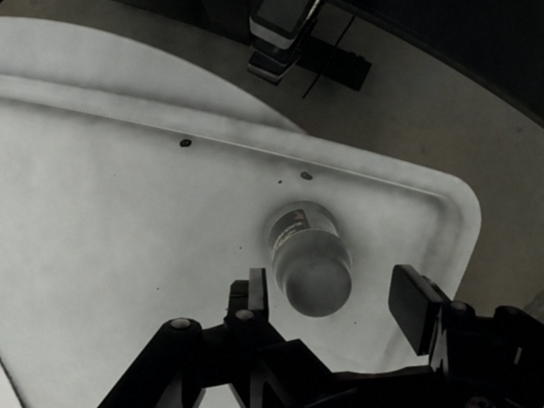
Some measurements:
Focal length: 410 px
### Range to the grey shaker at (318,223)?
Approx. 20.5 cm.

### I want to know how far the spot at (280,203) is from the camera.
Approx. 23.3 cm.

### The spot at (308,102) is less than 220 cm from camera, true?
Yes.

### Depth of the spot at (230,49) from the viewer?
Approx. 89.3 cm.

